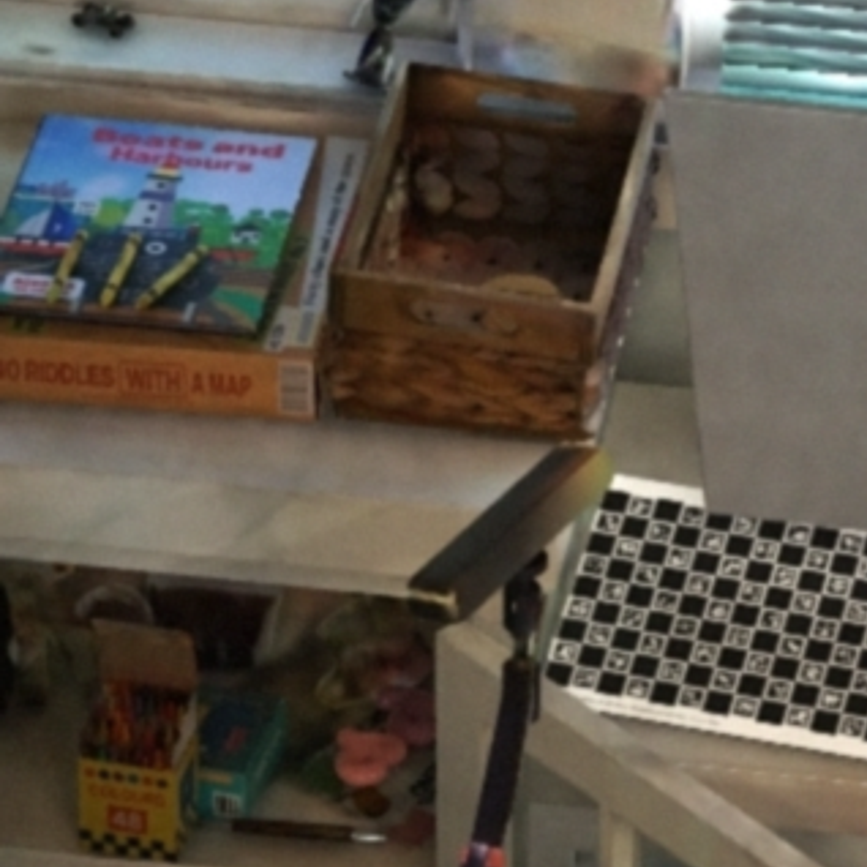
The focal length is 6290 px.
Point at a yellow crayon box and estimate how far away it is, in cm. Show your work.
Position in the image: (151, 808)
Edge pixels: (79, 738), (196, 742)
Span in pixels = sqrt((196 - 79)^2 + (742 - 738)^2) = 117 px
Actual span ≈ 8.5 cm
Depth = focal length * actual span / span in pixels = 6290 * 8.5 / 117 = 457.0 cm
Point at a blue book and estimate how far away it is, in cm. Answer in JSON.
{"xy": [178, 181], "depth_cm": 457.4}
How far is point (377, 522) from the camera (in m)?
4.374
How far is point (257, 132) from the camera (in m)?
4.652
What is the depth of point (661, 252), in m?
4.798
